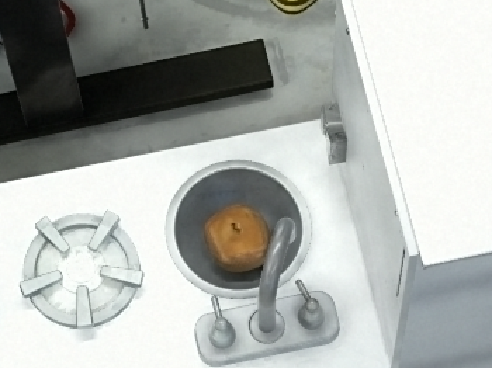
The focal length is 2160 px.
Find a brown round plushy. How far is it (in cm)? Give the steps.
Location: (227, 240)
Endpoints: (223, 208), (253, 268)
Size in the image = √((253 - 223)² + (268 - 208)²) = 67 px
Actual size ≈ 7.6 cm
Depth = focal length × actual size / size in the image = 2160 × 7.6 / 67 = 245.0 cm
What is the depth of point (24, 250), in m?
2.44
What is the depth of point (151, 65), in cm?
298.2
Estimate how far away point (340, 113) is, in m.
2.34
